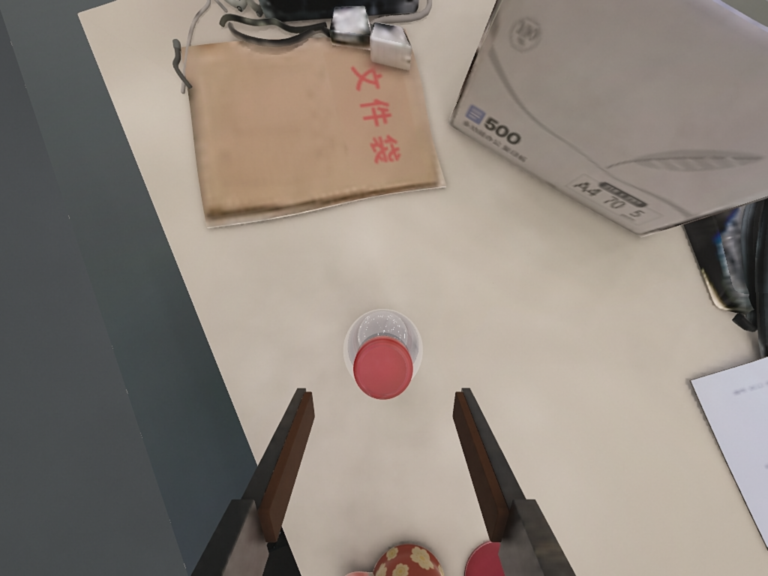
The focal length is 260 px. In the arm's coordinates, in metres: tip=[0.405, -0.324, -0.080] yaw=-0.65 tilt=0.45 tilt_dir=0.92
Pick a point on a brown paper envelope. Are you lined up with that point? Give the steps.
Brown paper envelope: at (361, 139)
Where the gripper would land: (383, 393)
Gap right in the picture ≈ -0.033 m
Gap up in the picture ≈ 0.296 m
Picture right, in the arm's axes = (cos(yaw), sin(yaw)) = (cos(-0.65), sin(-0.65)) = (0.796, -0.605)
Picture up, in the arm's axes = (-sin(yaw), cos(yaw)) = (0.605, 0.796)
Move = gap right · picture right + gap up · picture up = -0.033 · (0.796, -0.605) + 0.296 · (0.605, 0.796) = (0.153, 0.256) m
Target = tip + move = (0.405, -0.324) + (0.153, 0.256) = (0.558, -0.068) m
Distance to move = √(0.153² + 0.256²) = 0.298 m
Lined up (within 0.02 m)? 0.298 ≥ 0.02, so no
